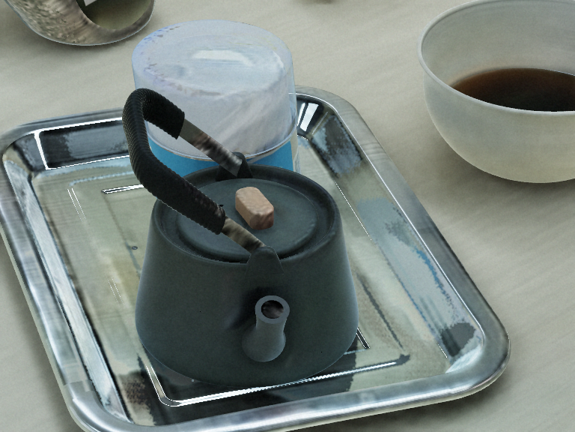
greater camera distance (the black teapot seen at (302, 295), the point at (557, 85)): point at (557, 85)
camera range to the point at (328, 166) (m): 1.07
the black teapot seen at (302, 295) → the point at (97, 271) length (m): 0.13
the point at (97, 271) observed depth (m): 1.00
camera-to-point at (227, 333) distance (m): 0.91
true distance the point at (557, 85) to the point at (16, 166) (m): 0.28
